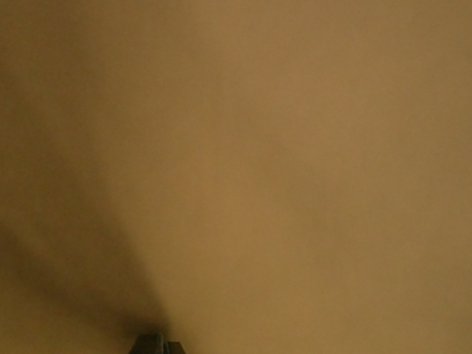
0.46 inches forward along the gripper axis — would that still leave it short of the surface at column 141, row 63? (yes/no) yes
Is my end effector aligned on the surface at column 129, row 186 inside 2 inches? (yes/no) yes
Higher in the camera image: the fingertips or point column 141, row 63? point column 141, row 63
